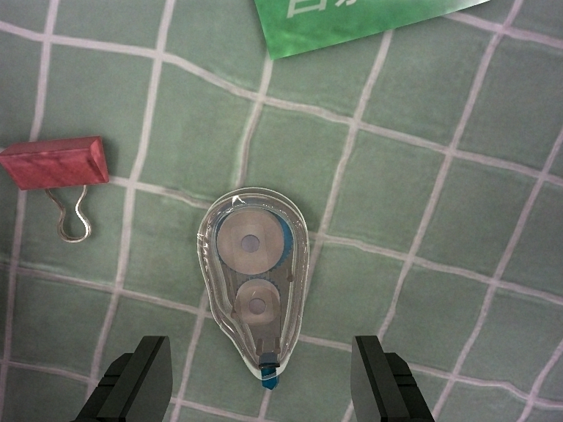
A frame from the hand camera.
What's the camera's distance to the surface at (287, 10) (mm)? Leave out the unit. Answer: 153
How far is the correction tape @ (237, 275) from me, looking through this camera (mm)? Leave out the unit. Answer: 170
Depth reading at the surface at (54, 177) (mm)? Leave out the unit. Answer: 166
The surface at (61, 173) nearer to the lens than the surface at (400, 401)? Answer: No.
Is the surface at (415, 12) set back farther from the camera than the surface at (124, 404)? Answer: Yes.
